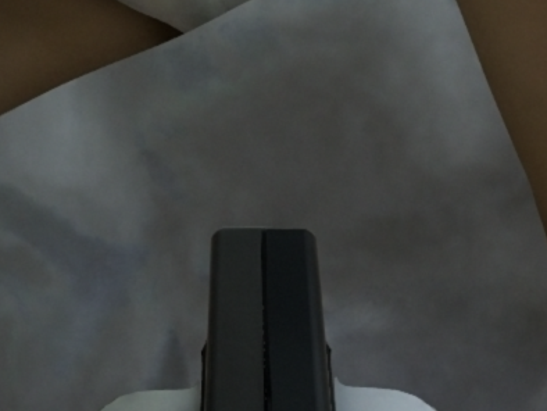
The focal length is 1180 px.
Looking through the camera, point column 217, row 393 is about one hundred twenty-four millimetres away.
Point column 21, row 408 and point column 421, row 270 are eighty-three millimetres apart.
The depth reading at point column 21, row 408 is two hundred thirty-one millimetres.
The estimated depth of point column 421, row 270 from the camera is two hundred twenty-five millimetres.
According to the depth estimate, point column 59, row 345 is two hundred twenty-nine millimetres from the camera.
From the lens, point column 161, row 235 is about two hundred twenty-nine millimetres away.
